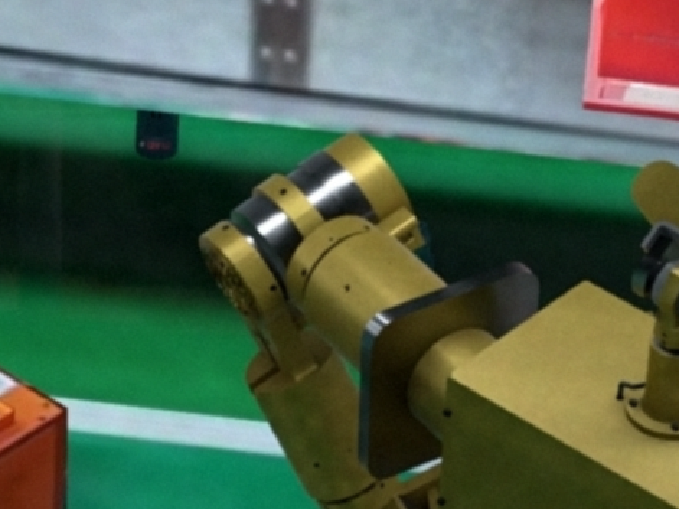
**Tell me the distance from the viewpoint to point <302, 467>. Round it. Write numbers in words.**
four hundred thirteen centimetres

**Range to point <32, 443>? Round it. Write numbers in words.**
four hundred thirty-four centimetres

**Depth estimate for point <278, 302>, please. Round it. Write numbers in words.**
four hundred four centimetres

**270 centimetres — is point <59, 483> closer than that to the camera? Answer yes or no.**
no

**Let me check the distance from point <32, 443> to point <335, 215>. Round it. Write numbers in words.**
forty-six centimetres

